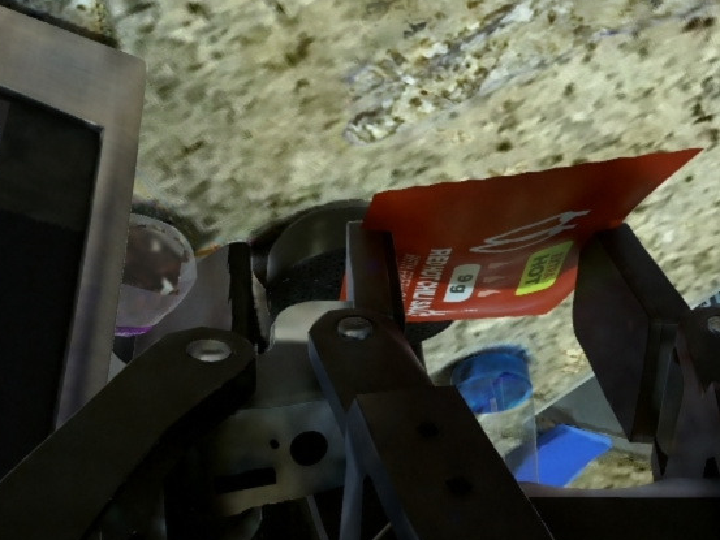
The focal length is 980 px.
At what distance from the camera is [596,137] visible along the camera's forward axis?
1.842 ft

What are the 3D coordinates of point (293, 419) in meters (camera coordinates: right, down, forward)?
(-0.008, 0.019, 0.122)

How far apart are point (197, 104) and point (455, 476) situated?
45.6 centimetres

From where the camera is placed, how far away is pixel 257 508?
0.13 metres

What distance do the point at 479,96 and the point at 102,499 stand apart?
0.46 metres

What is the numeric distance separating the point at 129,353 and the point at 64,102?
297mm

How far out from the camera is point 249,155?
1.835ft

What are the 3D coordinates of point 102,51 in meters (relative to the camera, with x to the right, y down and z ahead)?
(-0.120, -0.102, 0.453)

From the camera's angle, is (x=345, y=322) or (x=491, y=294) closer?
(x=345, y=322)

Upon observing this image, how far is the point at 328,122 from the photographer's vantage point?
1.776 ft

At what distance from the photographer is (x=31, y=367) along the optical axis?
1.146 ft

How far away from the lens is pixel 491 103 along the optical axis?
53.5 centimetres

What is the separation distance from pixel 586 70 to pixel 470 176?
98 mm

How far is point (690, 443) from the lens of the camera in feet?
0.38

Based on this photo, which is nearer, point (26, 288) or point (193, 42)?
point (26, 288)

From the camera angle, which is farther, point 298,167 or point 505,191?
point 298,167

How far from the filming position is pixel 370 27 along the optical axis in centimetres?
48.8
